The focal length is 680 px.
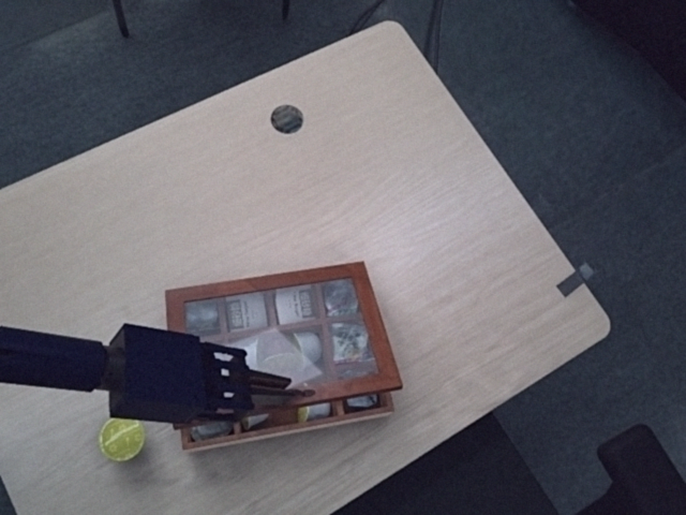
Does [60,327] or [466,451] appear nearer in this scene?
[60,327]

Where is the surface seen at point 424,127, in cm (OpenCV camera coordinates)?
(12.7, -20.1, 105.2)

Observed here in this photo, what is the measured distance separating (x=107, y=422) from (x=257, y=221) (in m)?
0.33

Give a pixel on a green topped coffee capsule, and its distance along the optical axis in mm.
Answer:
(125,433), 823 mm

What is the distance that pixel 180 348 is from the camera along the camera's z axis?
2.237 feet

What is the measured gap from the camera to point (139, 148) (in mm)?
989

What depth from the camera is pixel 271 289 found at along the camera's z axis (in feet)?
2.86

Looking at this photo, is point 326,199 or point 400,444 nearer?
point 400,444

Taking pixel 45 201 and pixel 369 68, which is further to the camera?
pixel 369 68

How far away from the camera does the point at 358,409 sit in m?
0.90

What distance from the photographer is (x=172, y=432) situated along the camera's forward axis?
2.837 ft

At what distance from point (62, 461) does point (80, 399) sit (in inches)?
3.02

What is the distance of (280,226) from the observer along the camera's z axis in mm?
973

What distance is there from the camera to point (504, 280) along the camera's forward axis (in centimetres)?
98.2

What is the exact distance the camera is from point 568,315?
975mm

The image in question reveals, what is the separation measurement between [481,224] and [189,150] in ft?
1.46

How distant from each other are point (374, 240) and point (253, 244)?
0.567 ft

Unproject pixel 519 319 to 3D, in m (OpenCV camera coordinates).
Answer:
(0.250, 0.087, 0.965)
